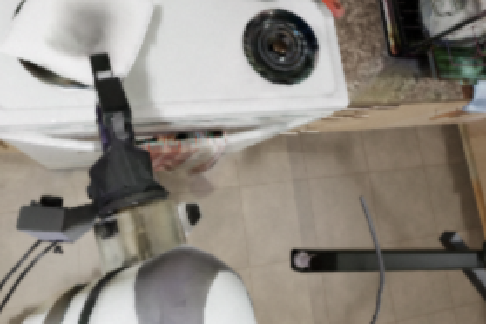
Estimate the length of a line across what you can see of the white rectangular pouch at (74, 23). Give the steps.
Real size ≈ 14.4 cm
Edge pixels: (24, 3), (139, 49)
Size in the image = √((139 - 24)² + (49 - 3)²) = 124 px
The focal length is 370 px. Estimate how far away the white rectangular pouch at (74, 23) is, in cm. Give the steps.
Depth = focal length × real size / size in the image = 370 × 14.4 / 124 = 43.0 cm
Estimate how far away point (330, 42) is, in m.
0.89
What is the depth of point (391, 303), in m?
1.77
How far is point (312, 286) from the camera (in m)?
1.69
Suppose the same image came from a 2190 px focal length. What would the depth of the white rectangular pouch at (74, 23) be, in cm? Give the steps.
Depth = focal length × real size / size in the image = 2190 × 14.4 / 124 = 254.3 cm
